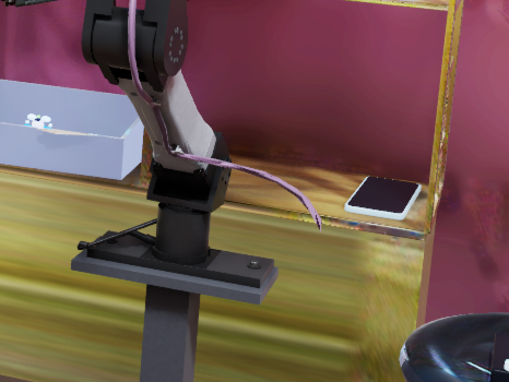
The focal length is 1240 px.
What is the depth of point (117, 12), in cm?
124.3
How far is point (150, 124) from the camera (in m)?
1.343
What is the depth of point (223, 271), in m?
1.406
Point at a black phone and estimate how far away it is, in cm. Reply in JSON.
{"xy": [375, 201], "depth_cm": 172.8}
